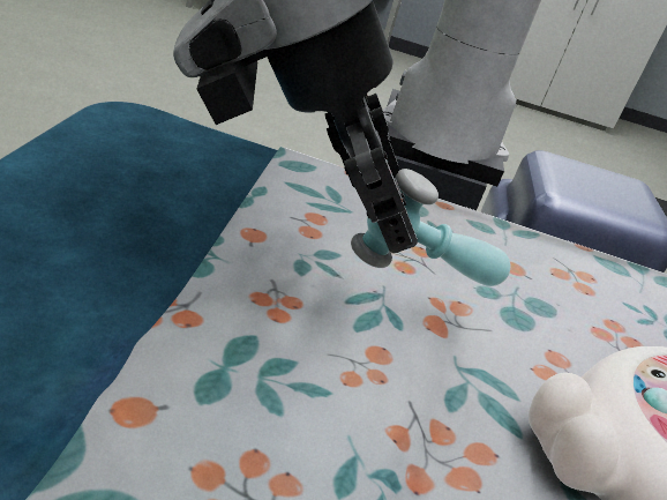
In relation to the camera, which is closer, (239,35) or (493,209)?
(239,35)

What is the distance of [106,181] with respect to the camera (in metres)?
0.63

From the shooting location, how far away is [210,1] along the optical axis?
1.332 feet

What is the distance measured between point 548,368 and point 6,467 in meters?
0.41

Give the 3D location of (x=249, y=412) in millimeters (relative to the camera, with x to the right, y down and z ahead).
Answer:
(-55, 107, 431)

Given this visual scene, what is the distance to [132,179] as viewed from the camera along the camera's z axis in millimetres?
644

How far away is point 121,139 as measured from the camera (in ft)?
2.33

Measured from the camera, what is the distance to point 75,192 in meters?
0.60

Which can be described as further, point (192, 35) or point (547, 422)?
point (547, 422)

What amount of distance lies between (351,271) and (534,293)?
19.1 cm

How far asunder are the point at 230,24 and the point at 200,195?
28.9 centimetres

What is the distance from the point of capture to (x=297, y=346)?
49.8 cm

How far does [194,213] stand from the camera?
62.2cm

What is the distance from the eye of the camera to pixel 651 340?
637 mm

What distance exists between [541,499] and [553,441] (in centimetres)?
3.8

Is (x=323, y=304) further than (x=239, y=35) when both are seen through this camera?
Yes

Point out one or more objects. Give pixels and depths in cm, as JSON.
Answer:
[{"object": "light blue toy hammer", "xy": [489, 271], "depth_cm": 51.5}]

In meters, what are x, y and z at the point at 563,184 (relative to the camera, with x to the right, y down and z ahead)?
(0.322, -0.092, 0.930)
